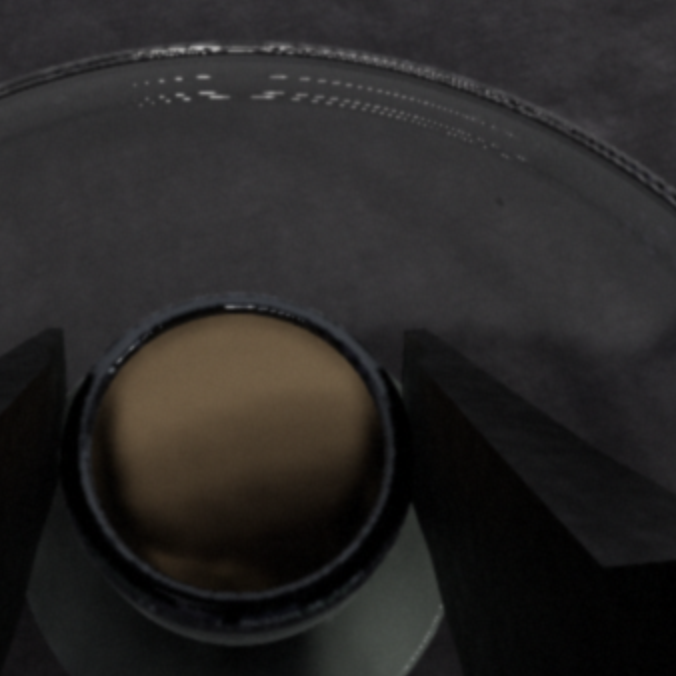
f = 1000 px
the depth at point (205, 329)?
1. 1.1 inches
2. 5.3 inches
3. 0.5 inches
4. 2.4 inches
2
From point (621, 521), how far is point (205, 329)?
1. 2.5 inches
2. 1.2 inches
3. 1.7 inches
1
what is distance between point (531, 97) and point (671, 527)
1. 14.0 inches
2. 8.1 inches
2
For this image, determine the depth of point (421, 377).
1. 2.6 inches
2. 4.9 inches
2
